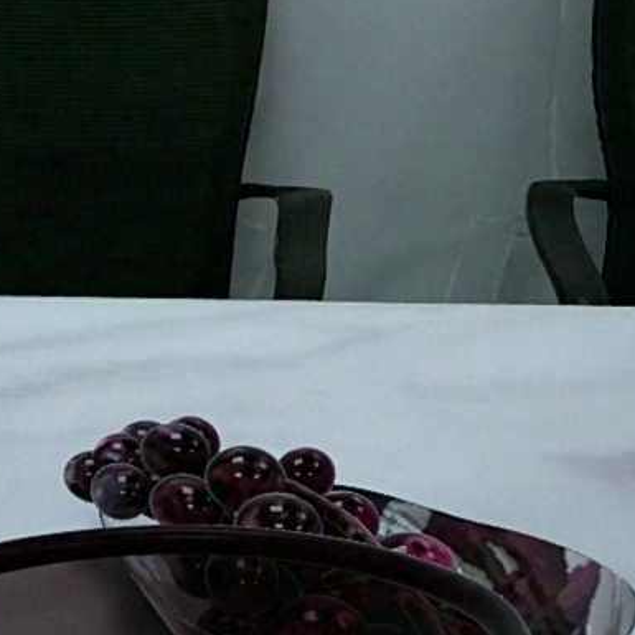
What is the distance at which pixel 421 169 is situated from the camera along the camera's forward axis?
136.6 centimetres

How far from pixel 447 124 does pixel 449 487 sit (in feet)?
3.12

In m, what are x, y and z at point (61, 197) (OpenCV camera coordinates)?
(-0.251, -0.118, 1.158)

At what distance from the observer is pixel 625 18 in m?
1.21

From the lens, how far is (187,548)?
18.6 cm

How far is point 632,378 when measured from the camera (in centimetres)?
56.7

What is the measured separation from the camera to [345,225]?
1.38 m

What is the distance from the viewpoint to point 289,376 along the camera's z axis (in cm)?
54.7

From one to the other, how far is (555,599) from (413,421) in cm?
19.1

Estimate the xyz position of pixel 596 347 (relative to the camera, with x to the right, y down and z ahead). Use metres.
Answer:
(0.138, 0.015, 0.606)

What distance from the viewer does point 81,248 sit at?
1176 millimetres

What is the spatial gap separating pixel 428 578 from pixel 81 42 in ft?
3.55

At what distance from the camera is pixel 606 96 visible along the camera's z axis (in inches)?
47.20

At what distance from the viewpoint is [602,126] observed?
1.20m

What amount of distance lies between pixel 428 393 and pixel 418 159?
85.4 centimetres

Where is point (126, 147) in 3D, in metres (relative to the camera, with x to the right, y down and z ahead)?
(-0.188, -0.166, 1.166)
